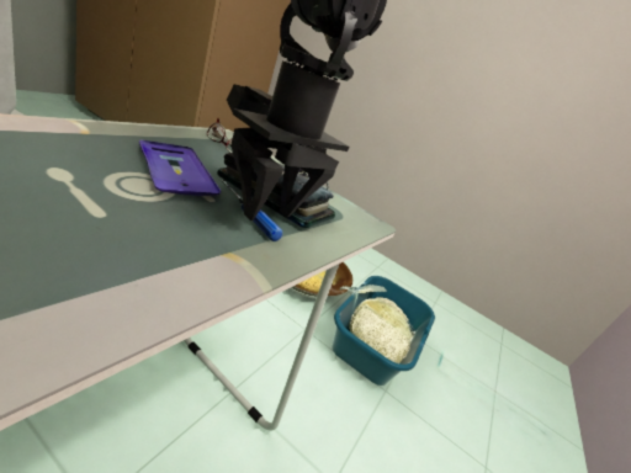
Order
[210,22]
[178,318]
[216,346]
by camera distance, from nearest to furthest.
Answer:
[178,318] → [216,346] → [210,22]

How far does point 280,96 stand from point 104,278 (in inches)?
8.14

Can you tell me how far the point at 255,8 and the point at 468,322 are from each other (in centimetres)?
165.6

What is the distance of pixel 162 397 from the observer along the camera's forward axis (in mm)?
745

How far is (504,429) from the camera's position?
1006mm

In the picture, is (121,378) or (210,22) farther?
(210,22)

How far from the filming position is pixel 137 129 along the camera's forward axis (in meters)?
0.52

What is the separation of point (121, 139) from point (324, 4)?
34.4cm

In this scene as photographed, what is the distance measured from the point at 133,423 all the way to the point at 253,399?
0.831 feet

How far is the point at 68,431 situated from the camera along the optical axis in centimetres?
63.3

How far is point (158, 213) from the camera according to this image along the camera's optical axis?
13.39 inches

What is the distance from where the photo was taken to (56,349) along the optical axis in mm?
189

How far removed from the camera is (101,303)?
0.23 meters

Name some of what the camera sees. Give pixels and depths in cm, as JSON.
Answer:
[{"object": "purple phone back cover", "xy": [169, 164], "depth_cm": 44.4}, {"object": "blue handled screwdriver", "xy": [261, 223], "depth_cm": 37.3}, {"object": "red framed eyeglasses", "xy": [218, 129], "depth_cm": 59.0}, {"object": "blue container", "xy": [375, 319], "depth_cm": 108.7}, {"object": "black phone", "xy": [316, 217], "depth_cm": 43.2}]

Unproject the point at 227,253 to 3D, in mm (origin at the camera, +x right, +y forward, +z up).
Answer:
(-84, 322, -16)

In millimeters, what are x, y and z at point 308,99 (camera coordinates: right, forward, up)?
(-6, 299, 121)

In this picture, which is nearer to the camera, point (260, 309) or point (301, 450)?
point (301, 450)

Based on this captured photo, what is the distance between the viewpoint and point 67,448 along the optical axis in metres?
0.61
